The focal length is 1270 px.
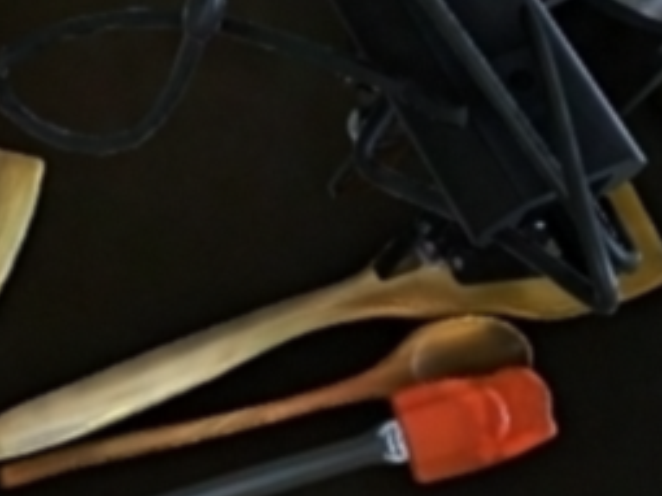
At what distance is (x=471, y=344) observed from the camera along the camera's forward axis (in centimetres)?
54.5

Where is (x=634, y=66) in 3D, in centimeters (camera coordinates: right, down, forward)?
(8.5, -5.1, 36.6)

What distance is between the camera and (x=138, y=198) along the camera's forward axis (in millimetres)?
585

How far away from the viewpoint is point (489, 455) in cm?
52.6

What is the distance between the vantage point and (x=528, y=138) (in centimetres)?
29.1

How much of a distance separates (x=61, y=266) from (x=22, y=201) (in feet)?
0.12

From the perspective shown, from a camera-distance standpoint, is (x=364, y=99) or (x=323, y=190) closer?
(x=364, y=99)

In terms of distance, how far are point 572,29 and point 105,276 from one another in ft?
0.93

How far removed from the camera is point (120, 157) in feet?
1.95

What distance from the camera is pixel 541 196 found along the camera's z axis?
294 mm

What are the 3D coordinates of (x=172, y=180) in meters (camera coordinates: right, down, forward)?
(-0.074, -0.031, 0.589)

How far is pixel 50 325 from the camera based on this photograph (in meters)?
0.56

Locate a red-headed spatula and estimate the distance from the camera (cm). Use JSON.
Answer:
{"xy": [442, 414], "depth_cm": 52.4}

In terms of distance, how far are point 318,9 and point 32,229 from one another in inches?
7.00

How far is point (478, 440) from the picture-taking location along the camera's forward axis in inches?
20.61

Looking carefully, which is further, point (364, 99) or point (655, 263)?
point (655, 263)

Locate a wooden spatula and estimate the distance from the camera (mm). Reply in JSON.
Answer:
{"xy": [1, 193], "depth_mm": 581}

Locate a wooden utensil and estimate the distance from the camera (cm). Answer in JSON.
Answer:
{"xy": [170, 375], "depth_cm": 53.1}

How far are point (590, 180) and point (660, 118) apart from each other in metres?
0.31
